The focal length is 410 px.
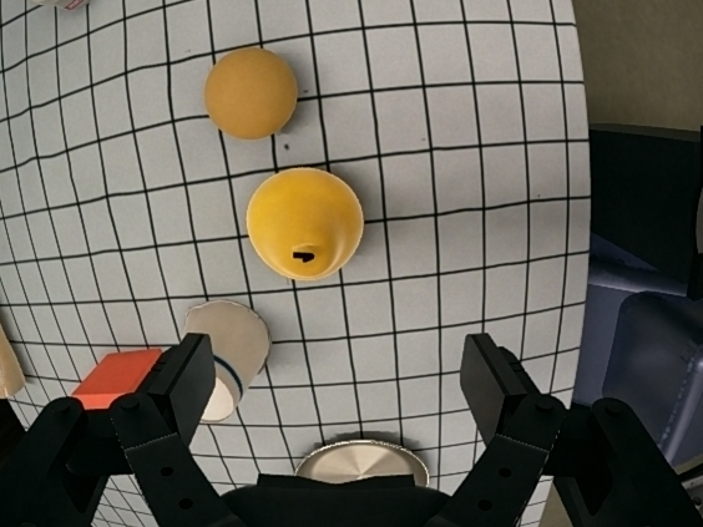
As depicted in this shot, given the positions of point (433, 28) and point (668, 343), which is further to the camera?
point (668, 343)

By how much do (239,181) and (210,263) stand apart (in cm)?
7.1

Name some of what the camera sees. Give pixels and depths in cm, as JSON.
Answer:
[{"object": "yellow pear", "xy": [323, 236], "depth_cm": 21.7}]

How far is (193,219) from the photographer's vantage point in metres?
0.29

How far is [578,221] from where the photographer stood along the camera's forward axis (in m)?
0.29

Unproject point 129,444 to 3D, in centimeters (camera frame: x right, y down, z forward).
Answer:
(-4.8, 4.1, 7.4)

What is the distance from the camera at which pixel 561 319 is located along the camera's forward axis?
323 millimetres

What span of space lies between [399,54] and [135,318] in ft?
1.01

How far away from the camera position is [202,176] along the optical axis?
0.931 ft

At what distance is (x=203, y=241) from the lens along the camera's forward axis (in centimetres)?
30.1

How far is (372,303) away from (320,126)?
139 millimetres

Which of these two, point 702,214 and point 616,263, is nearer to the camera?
point 702,214

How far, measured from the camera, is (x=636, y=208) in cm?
38.3

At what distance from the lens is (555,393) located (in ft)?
1.15

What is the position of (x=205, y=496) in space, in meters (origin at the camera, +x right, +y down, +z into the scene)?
(-0.025, 0.041, 0.059)

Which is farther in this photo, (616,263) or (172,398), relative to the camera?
(616,263)

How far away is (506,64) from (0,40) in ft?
1.47

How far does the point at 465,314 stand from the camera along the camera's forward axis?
320 millimetres
